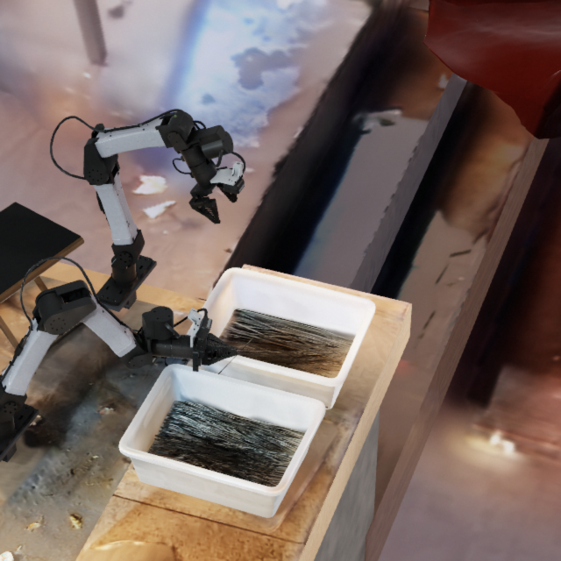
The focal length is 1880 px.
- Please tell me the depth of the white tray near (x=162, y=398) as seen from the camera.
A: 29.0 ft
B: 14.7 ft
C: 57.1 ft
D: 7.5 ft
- B
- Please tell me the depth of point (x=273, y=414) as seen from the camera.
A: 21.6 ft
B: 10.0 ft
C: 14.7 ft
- C
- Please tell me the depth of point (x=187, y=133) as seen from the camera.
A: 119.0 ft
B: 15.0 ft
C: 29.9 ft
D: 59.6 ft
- B
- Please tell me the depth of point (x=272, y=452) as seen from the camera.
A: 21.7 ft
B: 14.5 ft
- B
